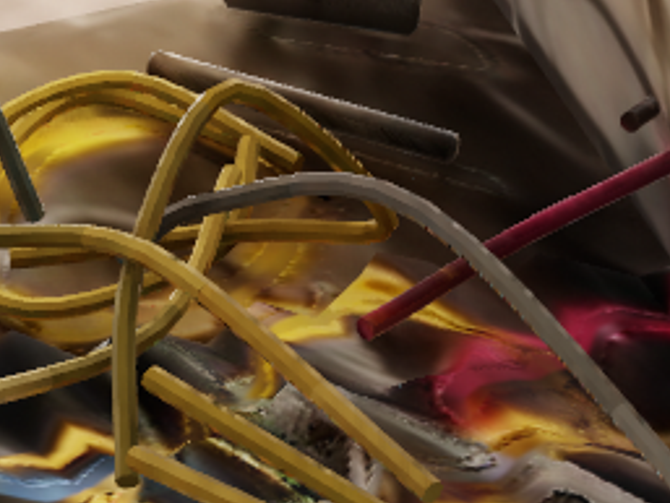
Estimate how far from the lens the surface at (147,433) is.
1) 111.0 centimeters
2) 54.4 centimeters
2) 54.4 centimeters
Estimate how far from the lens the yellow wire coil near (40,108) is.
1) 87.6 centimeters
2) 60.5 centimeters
2) 60.5 centimeters
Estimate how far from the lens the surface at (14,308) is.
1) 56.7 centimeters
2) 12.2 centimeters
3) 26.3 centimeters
1) 56.7 centimeters
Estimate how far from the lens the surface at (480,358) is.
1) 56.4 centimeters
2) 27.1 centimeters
1) 56.4 centimeters
